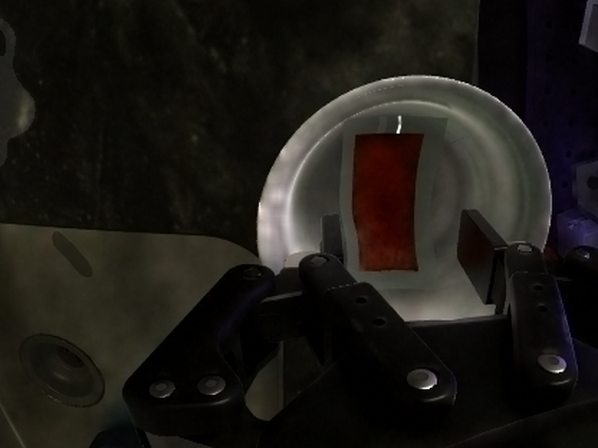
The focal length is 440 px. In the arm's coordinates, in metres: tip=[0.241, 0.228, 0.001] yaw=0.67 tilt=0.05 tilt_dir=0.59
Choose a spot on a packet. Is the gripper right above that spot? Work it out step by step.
Packet: at (383, 244)
Going straight down, the gripper lands at: (385, 205)
Error right in the image ~ -0.001 m
Error up in the image ~ -0.019 m
Image right, in the arm's axes = (cos(yaw), sin(yaw)) = (cos(0.67), sin(0.67)) = (0.784, 0.621)
Image up, in the arm's axes = (-sin(yaw), cos(yaw)) = (-0.621, 0.784)
Move = error right * image right + error up * image up = -0.001 * (0.784, 0.621) + (-0.019) * (-0.621, 0.784) = (0.011, -0.016) m
Target = tip + move = (0.241, 0.228) + (0.011, -0.016) = (0.252, 0.212) m
Length of the move = sqrt(0.011**2 + (-0.016)**2) = 0.019 m
Lined up (within 0.02 m)? 0.019 < 0.02, so yes
